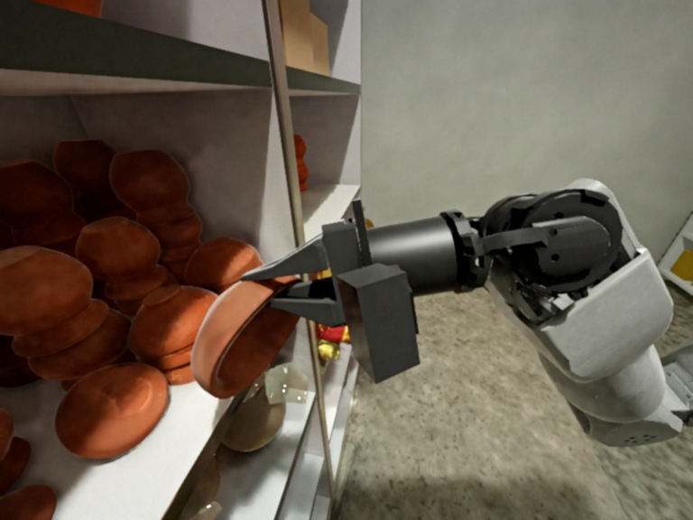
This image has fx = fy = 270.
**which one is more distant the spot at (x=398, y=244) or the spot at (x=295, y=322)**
The spot at (x=295, y=322).

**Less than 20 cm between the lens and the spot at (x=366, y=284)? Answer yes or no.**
Yes.

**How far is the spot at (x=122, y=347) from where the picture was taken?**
31.6 cm.

